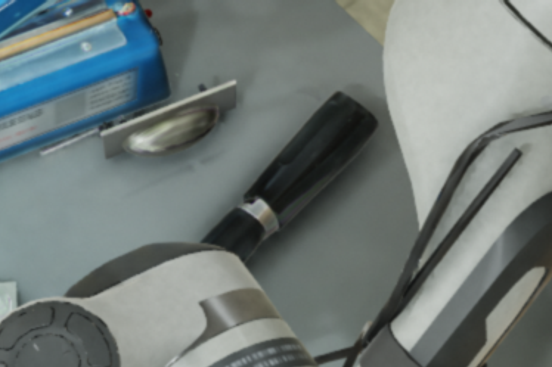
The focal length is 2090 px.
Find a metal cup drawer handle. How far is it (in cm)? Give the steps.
Location: (177, 134)
Edge pixels: (103, 151), (235, 100)
Span in pixels = sqrt((235 - 103)**2 + (151 - 100)**2) = 142 px
Actual span ~ 10.5 cm
Depth = focal length * actual span / span in pixels = 2090 * 10.5 / 142 = 154.5 cm
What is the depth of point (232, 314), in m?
1.044
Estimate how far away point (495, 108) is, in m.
0.921
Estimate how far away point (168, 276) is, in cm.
105.0
